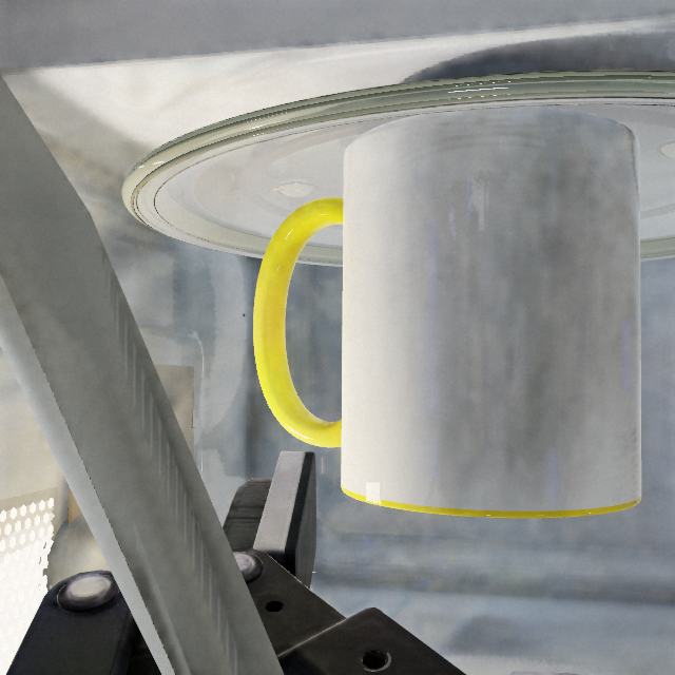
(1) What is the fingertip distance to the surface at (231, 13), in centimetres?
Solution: 12.2 centimetres
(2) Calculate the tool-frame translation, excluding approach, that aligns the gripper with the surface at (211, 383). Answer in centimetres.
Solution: Left by 11.6 centimetres and down by 6.3 centimetres
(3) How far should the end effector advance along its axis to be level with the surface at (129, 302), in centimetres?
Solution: 14.3 centimetres
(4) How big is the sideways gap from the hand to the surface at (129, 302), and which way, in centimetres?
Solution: Left by 12.9 centimetres
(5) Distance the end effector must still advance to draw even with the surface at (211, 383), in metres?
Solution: 0.218 metres
